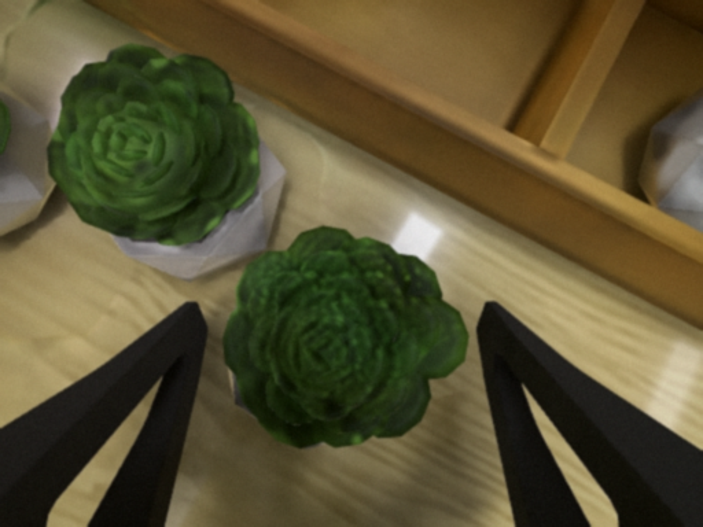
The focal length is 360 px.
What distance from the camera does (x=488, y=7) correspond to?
0.157 meters

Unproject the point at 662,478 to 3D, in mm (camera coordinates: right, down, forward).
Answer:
(46, 32, 53)

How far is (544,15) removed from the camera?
0.157 m

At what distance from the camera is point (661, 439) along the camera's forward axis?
0.060m

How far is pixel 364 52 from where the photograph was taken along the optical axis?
0.154 metres

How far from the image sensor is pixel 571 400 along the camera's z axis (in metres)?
0.069

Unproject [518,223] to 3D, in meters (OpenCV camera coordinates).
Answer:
(0.065, -0.016, 0.141)

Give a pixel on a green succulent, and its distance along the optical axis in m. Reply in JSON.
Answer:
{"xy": [345, 338], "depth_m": 0.096}

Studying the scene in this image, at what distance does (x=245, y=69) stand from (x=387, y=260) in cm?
9.3

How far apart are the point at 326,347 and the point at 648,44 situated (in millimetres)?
188

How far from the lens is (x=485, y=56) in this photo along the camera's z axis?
15.5 centimetres

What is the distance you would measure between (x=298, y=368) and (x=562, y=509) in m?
0.073

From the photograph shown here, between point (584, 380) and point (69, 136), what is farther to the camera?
point (69, 136)

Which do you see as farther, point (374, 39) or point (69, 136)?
point (374, 39)

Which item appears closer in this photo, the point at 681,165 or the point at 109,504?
the point at 109,504

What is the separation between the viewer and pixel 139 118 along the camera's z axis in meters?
0.100

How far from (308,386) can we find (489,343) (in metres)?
0.054

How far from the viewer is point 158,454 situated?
0.093 meters
